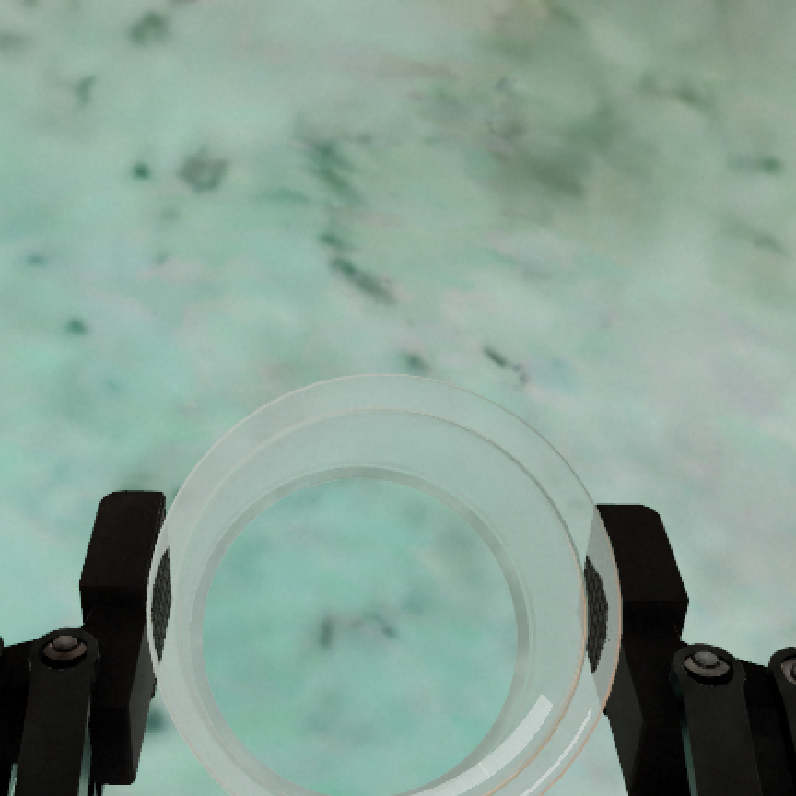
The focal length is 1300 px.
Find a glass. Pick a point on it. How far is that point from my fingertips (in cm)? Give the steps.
Where the fingertips would meet: pixel (376, 569), depth ≈ 16.4 cm
Glass: pixel (378, 632), depth ≈ 13.9 cm
Ahead = object depth - fingertip depth = 13.9 - 16.4 = -2.5 cm
Right of the fingertips ≈ -0.1 cm
Down from the fingertips ≈ 0.3 cm
Straight-line distance = √(ahead² + right² + down²) = √((-2.5)² + (-0.1)² + 0.3²) = 2.5 cm
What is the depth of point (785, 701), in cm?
13.4
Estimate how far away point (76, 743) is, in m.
0.128
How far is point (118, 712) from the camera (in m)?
0.136
